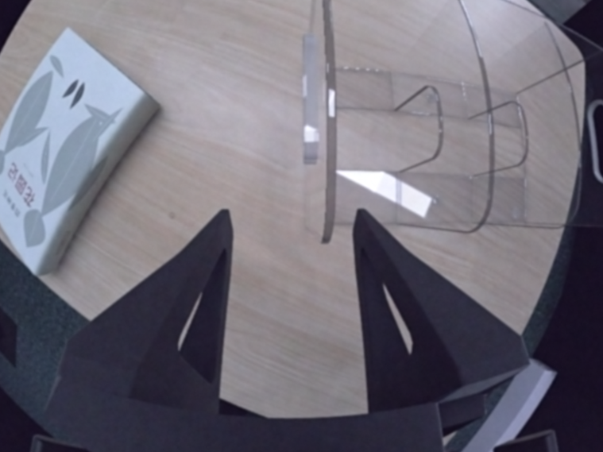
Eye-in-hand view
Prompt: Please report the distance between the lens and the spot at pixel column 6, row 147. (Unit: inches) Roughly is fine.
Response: 7 inches

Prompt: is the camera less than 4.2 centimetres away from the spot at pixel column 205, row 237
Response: no

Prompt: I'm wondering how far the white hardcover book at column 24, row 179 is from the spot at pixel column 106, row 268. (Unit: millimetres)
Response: 127 millimetres

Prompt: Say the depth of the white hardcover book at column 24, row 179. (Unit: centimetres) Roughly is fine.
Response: 19 centimetres

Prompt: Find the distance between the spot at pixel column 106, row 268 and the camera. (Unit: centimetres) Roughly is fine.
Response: 24 centimetres

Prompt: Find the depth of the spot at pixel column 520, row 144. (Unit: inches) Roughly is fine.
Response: 10 inches

